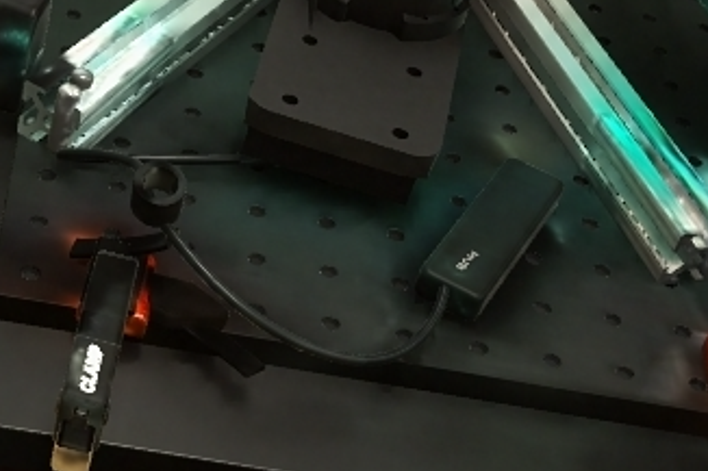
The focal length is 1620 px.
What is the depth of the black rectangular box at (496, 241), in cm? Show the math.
True span ≈ 2.5 cm
Edge pixels: (461, 217), (519, 258)
Span in pixels = sqrt((519 - 461)^2 + (258 - 217)^2) = 71 px
Distance from the camera = focal length * true span / span in pixels = 1620 * 2.5 / 71 = 57.0 cm
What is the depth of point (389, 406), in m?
0.532
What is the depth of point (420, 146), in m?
0.561
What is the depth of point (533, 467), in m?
0.522
